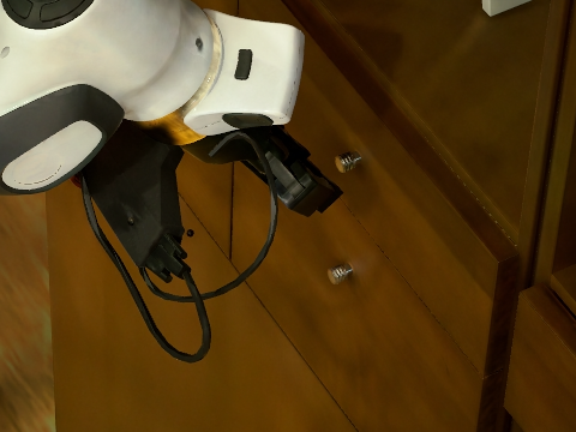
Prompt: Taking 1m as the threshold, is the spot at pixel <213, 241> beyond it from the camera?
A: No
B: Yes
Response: B

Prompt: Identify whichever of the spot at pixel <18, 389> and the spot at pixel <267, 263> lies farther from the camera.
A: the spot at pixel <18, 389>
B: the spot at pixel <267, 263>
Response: A

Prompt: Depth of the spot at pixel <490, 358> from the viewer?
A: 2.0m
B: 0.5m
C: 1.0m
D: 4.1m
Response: A

